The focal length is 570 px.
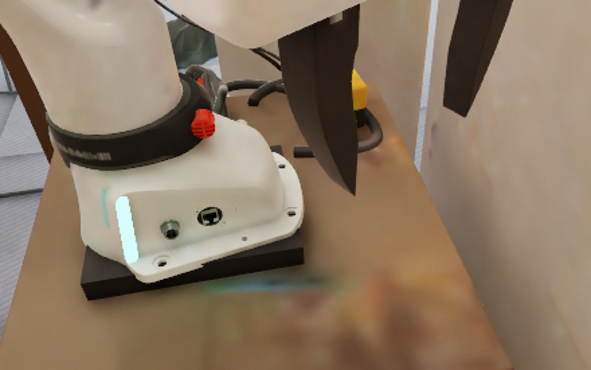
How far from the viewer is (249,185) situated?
54.2 centimetres

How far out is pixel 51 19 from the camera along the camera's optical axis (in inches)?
16.45

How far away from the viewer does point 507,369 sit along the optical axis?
0.464 metres

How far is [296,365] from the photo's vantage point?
1.597ft

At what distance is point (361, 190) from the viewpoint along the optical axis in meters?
0.650

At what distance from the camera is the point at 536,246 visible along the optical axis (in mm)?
584

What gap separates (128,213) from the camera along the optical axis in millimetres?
517

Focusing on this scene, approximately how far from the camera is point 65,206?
0.663m

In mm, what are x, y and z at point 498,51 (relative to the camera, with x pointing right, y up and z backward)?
(245, 159, -646)

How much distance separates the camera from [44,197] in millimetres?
678

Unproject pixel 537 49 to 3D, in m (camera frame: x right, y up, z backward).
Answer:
(0.248, 0.138, -0.545)

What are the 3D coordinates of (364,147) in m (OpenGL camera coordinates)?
(0.091, 0.047, -0.701)

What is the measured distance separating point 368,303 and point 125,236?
0.228 meters
